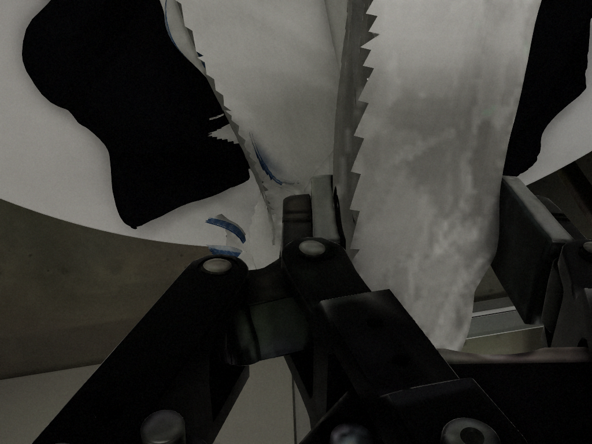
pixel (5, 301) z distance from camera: 1410 millimetres
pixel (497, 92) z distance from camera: 136 millimetres
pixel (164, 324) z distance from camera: 102 millimetres
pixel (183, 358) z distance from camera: 94 millimetres
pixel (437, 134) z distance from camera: 130 millimetres
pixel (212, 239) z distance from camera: 522 millimetres
